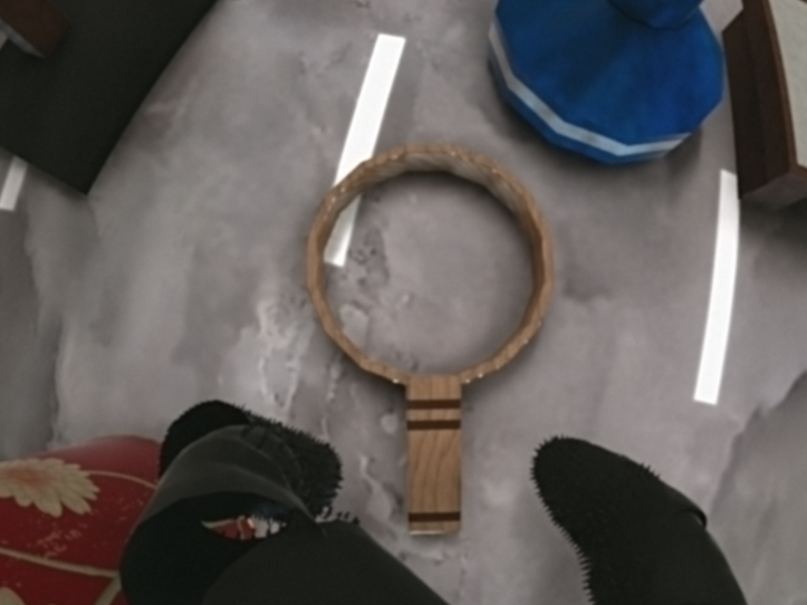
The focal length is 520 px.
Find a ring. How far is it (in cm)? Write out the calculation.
Pixel: (435, 482)
Edges: (360, 367), (553, 286)
Apparent size = √((553 − 360)² + (367 − 286)²) = 209 px
True size ≈ 6.2 cm
Depth = focal length × true size / apparent size = 520 × 6.2 / 209 = 15.4 cm
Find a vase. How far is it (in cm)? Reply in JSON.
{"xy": [626, 57], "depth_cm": 12.7}
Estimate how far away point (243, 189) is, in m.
0.169
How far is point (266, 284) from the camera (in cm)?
16.8
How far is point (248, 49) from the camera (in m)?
0.173
